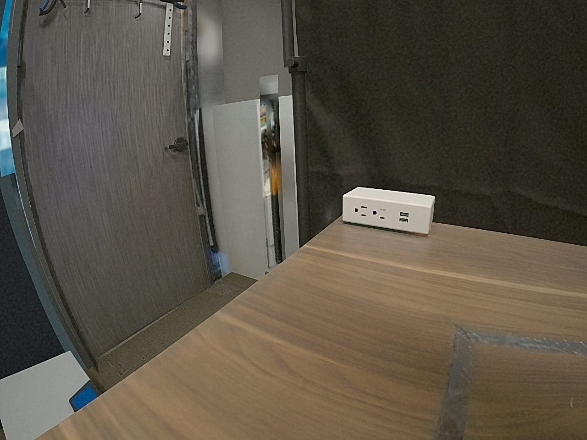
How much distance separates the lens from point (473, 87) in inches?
13.28

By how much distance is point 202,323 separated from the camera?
0.239m

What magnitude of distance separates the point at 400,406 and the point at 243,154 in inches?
63.01

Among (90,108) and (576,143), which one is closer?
(576,143)

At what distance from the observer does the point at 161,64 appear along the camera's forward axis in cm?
125.5

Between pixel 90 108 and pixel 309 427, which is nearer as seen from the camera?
pixel 309 427

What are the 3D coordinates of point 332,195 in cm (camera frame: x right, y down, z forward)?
(7.4, -4.6, 53.7)

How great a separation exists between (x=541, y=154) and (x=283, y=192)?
133.2 cm

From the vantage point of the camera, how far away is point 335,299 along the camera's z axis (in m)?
0.268

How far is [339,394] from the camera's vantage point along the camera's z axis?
0.163 metres

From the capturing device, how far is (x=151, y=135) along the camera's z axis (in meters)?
1.310

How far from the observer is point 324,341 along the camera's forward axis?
214 millimetres

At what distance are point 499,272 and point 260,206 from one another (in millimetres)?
1483

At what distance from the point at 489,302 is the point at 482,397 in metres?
0.122

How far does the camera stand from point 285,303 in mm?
267

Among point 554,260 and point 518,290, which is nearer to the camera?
point 518,290

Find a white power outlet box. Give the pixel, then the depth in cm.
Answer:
(411,215), 39.1 cm

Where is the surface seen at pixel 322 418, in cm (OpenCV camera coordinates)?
(1.8, 12.3, 14.6)
